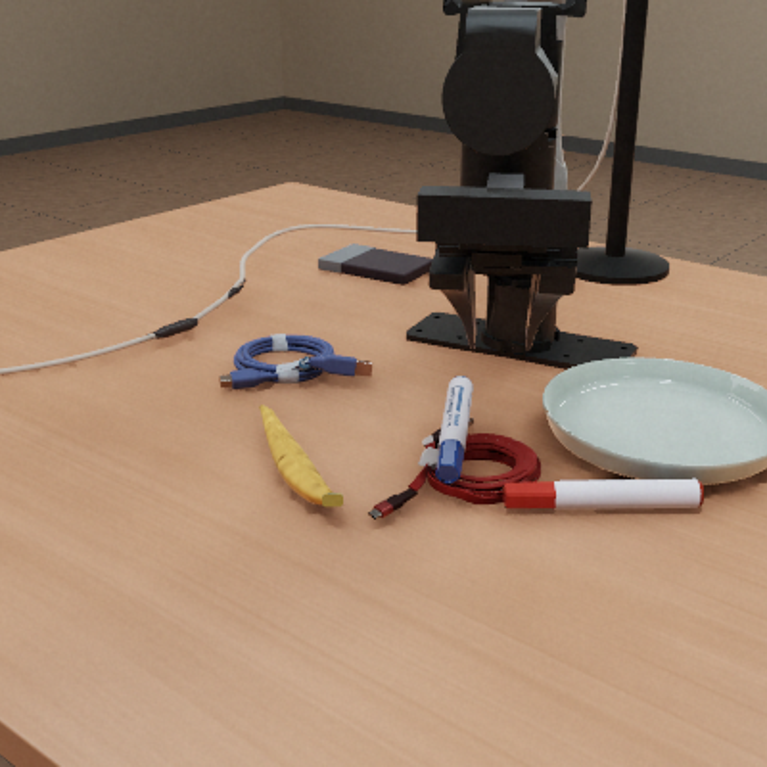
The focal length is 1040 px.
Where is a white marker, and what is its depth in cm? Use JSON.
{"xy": [645, 495], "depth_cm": 65.7}
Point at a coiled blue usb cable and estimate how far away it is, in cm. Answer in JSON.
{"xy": [250, 349], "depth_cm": 88.8}
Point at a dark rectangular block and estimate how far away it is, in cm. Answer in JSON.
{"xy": [374, 259], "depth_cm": 112.2}
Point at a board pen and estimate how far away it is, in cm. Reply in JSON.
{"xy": [457, 424], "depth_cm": 70.8}
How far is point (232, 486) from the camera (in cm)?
68.9
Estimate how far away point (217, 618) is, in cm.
55.7
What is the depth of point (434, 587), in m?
0.585
